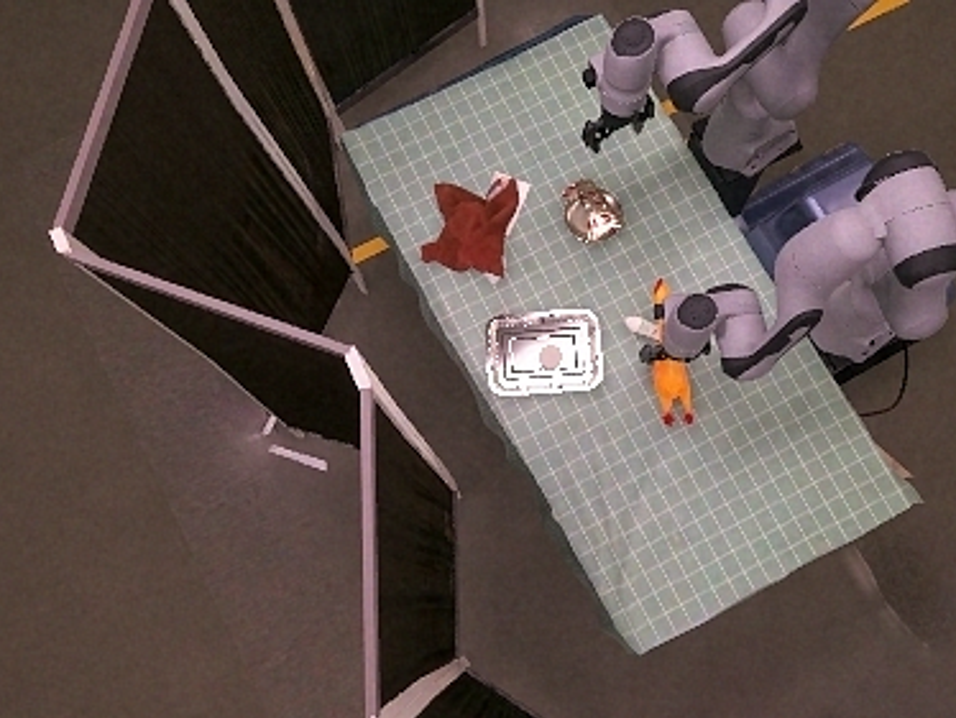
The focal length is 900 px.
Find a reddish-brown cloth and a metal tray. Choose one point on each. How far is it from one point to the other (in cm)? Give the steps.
Reddish-brown cloth: at (481, 238), depth ≈ 203.4 cm
Metal tray: at (566, 325), depth ≈ 204.0 cm
Difference in the image plane ≈ 27.4 cm
Depth difference = 204.0 - 203.4 = 0.6 cm
Total distance = √(difference in the image plane² + depth difference²) = √(27.4² + 0.6²) = 27.4 cm
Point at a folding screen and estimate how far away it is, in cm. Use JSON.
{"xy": [180, 195], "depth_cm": 160.5}
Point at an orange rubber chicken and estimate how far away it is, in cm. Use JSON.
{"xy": [665, 376], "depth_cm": 195.0}
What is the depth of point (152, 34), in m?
1.401
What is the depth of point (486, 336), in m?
2.020
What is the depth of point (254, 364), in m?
1.676
